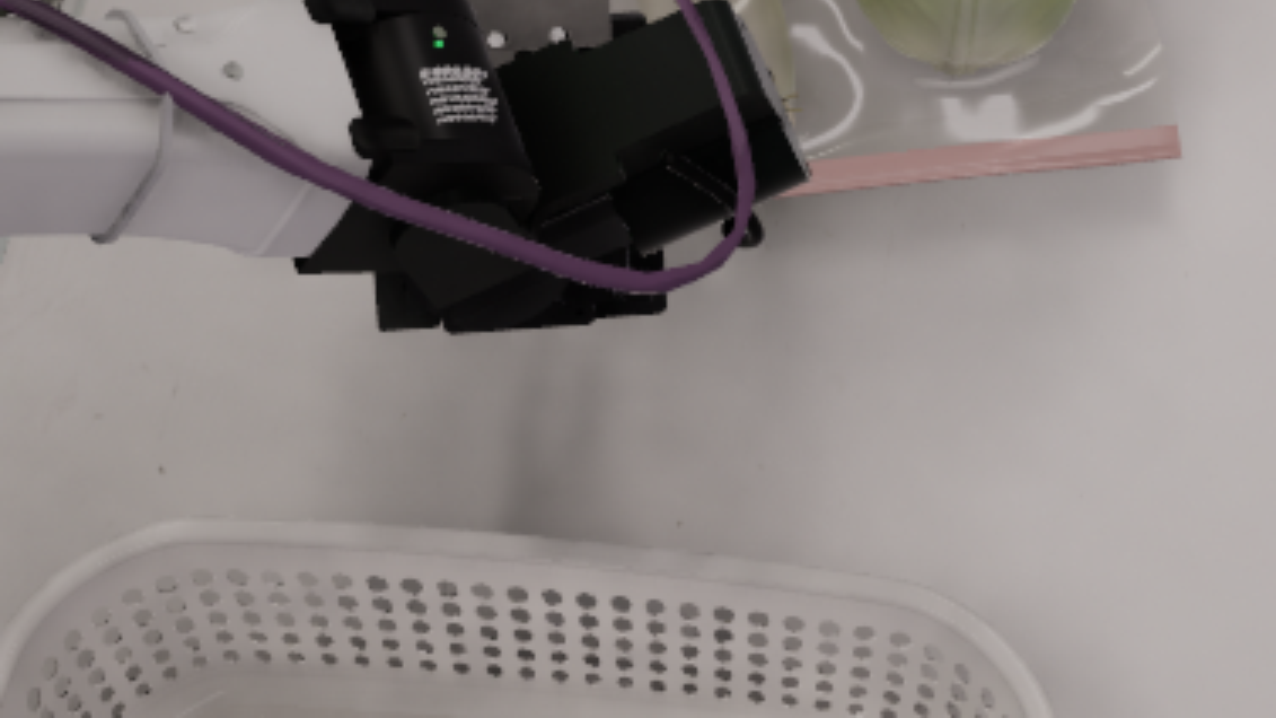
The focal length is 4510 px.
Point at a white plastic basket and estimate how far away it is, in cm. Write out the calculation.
Pixel: (228, 692)
Edges: (11, 616), (984, 616)
Size in the image = 984 - 11 = 973 px
Physical size ~ 31.7 cm
Distance from the camera = focal length * physical size / size in the image = 4510 * 31.7 / 973 = 146.9 cm
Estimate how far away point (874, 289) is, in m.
1.632
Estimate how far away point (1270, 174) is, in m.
1.659
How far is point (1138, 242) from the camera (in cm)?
164.3
